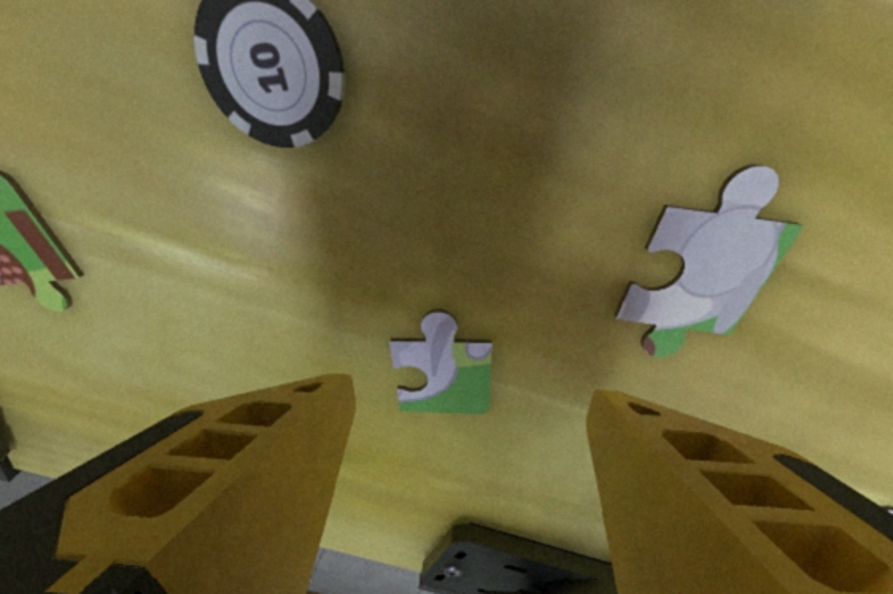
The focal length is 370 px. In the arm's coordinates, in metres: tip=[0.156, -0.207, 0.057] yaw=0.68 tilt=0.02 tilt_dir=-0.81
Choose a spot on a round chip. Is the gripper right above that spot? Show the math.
Round chip: pixel (258, 84)
Where the gripper would land: (470, 302)
Gap right in the image ≈ -0.061 m
Gap up in the image ≈ 0.070 m
Image right, in the arm's axes = (cos(yaw), sin(yaw)) = (cos(0.68), sin(0.68)) = (0.778, 0.629)
Image up, in the arm's axes = (-sin(yaw), cos(yaw)) = (-0.629, 0.778)
Move = gap right × image right + gap up × image up = -0.061 × (0.778, 0.629) + 0.070 × (-0.629, 0.778) = (-0.091, 0.016) m
New position = tip + move = (0.156, -0.207) + (-0.091, 0.016) = (0.065, -0.191) m
Length of the move = √((-0.091)² + 0.016²) = 0.092 m
Lined up (within 0.02 m)? 0.092 ≥ 0.02, so no
